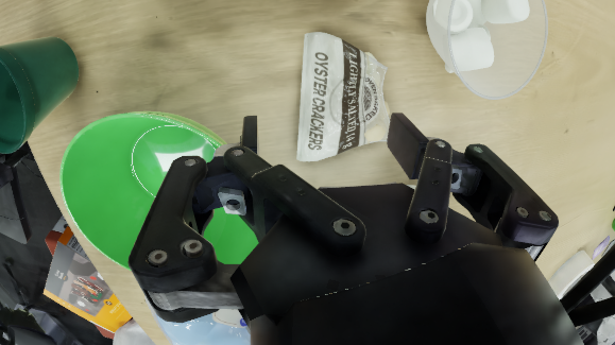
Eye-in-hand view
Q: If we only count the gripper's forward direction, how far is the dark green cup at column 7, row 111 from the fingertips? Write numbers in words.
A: fourteen millimetres
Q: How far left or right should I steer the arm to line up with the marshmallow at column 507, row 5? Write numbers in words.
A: right by one hundred twenty-four millimetres
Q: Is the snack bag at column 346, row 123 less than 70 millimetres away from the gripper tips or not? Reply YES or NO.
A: YES
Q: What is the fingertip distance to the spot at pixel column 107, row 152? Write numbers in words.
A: one hundred seventy-one millimetres
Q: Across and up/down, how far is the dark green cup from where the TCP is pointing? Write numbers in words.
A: left by two hundred forty millimetres, then up by nine millimetres
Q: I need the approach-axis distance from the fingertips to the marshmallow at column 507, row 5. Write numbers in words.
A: seven millimetres
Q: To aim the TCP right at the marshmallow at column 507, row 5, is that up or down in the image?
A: up
